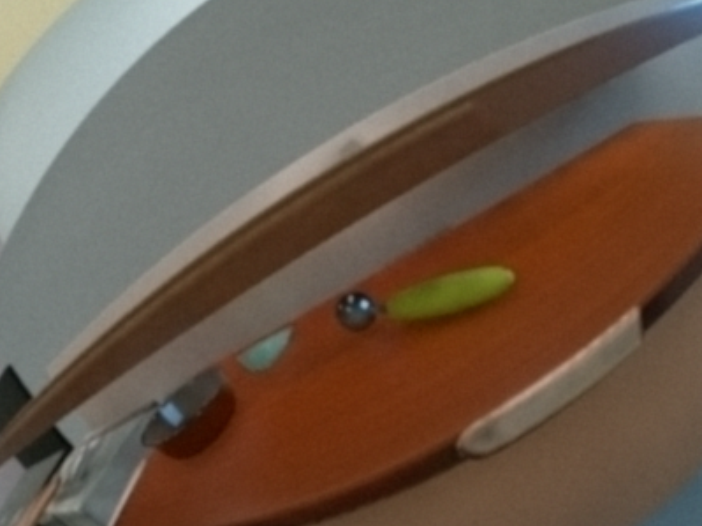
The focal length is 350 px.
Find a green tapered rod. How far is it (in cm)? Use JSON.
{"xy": [461, 296], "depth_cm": 24.6}
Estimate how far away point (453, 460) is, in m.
0.161
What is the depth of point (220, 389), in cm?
28.2
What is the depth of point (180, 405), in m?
0.324
